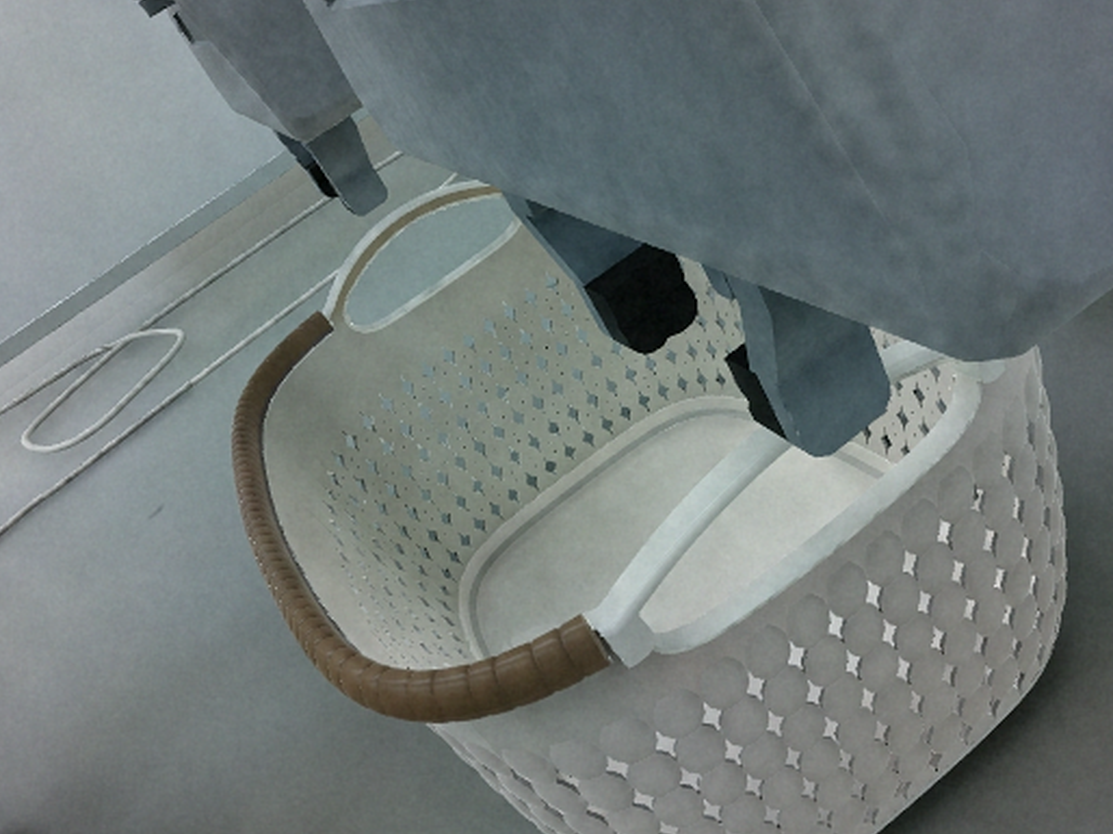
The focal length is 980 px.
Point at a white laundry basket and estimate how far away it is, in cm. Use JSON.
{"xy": [722, 705], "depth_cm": 23.6}
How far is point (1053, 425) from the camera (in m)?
0.40
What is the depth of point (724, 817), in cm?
25.7
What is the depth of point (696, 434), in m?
0.50
